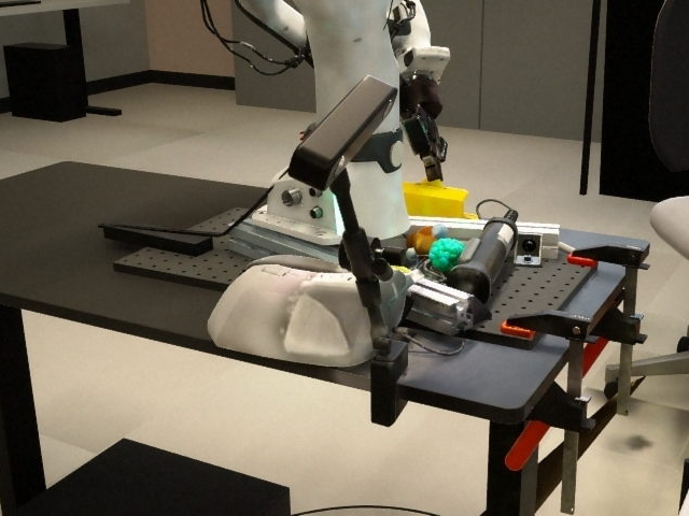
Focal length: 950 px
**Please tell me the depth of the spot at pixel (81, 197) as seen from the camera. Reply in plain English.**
Maybe 172 centimetres.

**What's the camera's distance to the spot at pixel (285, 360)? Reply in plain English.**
107 centimetres or so.

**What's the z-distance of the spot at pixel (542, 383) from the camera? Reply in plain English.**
Approximately 100 centimetres.

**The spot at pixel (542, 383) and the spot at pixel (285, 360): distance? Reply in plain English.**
I'd say 28 centimetres.

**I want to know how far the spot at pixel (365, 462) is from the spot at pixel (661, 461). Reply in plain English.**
About 68 centimetres.

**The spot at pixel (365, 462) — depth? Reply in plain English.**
That's 220 centimetres.

